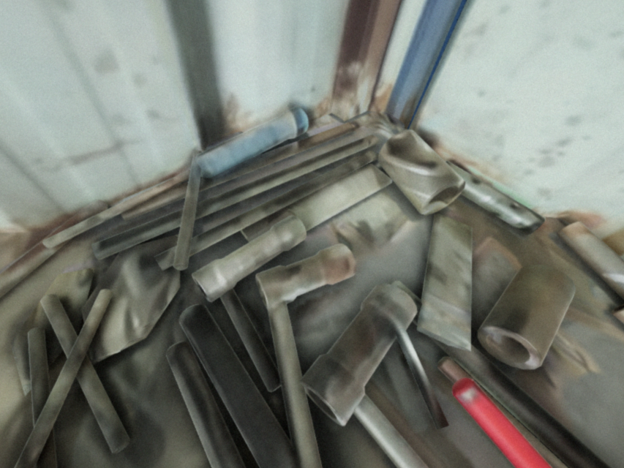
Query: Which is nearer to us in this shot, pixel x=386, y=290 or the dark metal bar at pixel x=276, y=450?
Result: the dark metal bar at pixel x=276, y=450
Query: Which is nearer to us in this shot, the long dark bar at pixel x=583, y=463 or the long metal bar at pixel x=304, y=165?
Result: the long dark bar
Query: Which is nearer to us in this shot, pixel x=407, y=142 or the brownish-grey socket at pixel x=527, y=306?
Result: the brownish-grey socket at pixel x=527, y=306
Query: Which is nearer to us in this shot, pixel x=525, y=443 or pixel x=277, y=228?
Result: pixel x=525, y=443
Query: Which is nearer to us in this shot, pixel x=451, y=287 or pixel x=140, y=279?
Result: pixel x=140, y=279
